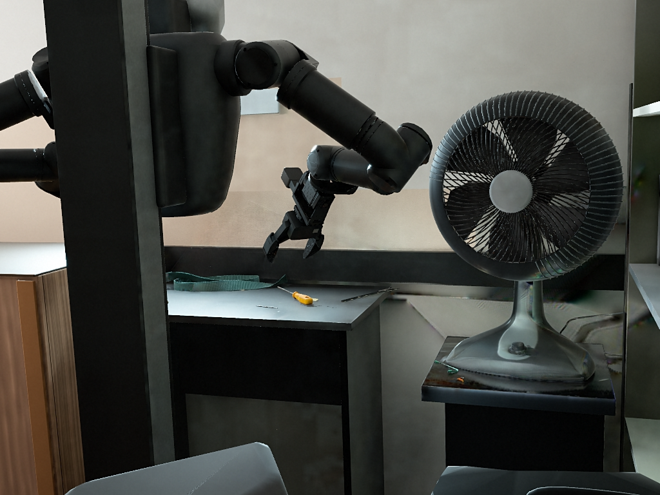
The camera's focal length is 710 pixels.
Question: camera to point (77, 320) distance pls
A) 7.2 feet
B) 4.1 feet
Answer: B

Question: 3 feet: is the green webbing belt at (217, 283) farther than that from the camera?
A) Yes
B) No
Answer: A

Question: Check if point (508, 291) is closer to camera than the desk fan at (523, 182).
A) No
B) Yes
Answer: A

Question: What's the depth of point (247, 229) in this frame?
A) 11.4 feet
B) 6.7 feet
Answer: B

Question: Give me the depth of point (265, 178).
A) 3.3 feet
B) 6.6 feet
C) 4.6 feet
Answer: B

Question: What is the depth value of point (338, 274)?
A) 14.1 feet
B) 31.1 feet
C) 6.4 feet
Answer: C

